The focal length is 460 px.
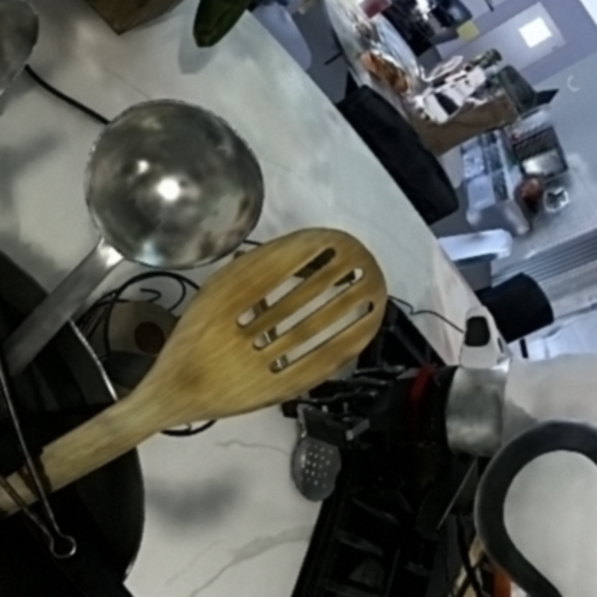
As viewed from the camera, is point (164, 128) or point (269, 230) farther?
point (269, 230)

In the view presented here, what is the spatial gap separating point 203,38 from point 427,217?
2.946ft

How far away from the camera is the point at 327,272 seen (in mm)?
172

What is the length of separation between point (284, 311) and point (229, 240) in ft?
0.137

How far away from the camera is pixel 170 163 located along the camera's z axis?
19.9cm

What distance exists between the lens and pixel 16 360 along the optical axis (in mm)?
184

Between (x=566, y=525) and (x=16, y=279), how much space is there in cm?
31.0

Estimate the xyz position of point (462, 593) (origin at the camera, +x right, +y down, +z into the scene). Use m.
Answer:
(0.315, 0.531, 0.692)

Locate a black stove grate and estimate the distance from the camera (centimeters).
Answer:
(417, 570), 58.3 centimeters

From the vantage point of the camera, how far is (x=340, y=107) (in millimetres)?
968

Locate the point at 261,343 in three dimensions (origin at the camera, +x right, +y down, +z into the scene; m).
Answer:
(-0.040, 0.049, 0.504)

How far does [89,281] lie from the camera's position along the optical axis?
0.176 metres

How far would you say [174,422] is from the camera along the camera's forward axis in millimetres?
189

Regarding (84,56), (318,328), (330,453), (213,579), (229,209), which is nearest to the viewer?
(318,328)

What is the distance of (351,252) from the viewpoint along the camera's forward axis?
0.170 meters

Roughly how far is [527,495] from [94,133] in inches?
18.23

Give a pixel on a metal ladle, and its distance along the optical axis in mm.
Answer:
[169,151], 195 mm

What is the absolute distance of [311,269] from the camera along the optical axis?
22.06 inches

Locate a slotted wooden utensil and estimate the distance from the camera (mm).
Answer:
[206,383], 184 mm
